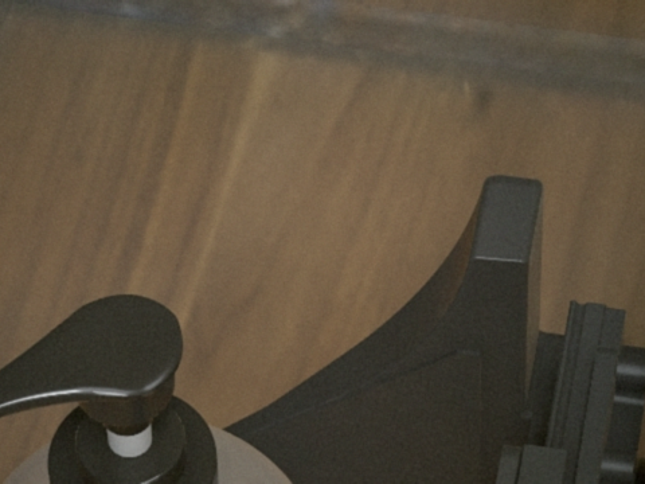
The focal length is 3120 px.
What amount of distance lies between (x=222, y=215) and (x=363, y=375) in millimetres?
291

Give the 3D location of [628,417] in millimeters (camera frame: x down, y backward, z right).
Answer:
(31, -550, 54)

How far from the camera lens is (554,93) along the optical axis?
0.90 metres

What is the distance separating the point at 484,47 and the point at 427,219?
63 millimetres

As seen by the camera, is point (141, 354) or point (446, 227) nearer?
point (141, 354)

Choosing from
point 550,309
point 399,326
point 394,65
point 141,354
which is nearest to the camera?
point 141,354

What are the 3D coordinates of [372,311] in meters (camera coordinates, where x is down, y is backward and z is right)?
(0.019, -0.857, 0.014)

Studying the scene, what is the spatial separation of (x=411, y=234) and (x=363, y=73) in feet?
0.20

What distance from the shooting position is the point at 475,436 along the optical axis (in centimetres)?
60.0

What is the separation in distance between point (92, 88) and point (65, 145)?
0.02 meters

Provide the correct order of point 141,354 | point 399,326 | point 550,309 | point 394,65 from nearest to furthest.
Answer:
point 141,354 → point 399,326 → point 550,309 → point 394,65

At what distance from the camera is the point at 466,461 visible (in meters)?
0.61

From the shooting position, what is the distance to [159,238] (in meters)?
0.88

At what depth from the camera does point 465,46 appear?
2.983ft

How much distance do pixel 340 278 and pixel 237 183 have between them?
0.05 metres

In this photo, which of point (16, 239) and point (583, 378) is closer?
point (583, 378)

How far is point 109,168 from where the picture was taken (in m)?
0.89

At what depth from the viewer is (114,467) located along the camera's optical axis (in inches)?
21.61

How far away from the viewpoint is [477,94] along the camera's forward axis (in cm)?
89.9

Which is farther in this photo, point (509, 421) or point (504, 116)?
point (504, 116)

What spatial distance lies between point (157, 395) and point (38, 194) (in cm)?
36.8

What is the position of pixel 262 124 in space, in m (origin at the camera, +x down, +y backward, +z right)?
(-0.034, -0.899, -0.017)

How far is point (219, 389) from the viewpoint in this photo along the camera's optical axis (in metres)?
0.85
